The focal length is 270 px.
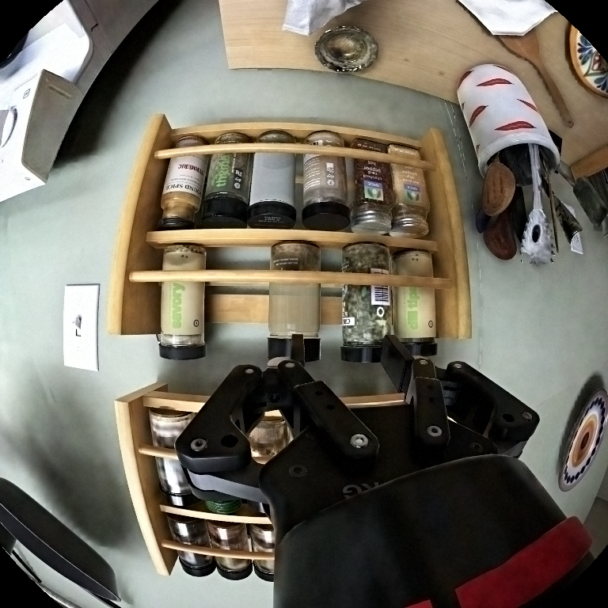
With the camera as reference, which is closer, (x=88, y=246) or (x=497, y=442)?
(x=497, y=442)

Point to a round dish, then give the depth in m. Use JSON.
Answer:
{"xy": [334, 43], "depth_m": 0.261}

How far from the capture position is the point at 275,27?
9.12 inches

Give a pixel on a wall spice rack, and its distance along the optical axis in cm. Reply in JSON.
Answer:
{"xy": [138, 236], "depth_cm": 20.8}

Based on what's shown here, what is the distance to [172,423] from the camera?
0.686 ft

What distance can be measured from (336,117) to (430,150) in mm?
161

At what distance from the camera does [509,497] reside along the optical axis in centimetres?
2.8

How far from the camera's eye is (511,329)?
323mm

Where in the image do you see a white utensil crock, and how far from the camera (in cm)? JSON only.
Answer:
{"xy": [482, 94], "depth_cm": 24.5}

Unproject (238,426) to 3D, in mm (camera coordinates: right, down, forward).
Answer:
(-26, 49, 97)

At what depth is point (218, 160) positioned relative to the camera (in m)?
0.238

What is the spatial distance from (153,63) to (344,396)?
2.201ft

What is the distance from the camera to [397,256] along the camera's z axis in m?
0.251

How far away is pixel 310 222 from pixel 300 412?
7.76 inches

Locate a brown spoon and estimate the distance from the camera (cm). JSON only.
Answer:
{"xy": [500, 232], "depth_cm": 31.7}

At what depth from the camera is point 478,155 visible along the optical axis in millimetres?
297

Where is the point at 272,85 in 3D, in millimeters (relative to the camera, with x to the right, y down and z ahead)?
(-49, -346, 321)

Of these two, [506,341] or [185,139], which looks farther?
[506,341]

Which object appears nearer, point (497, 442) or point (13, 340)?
point (497, 442)

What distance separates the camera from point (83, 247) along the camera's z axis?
0.913 ft

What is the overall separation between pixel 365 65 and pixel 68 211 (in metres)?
0.504
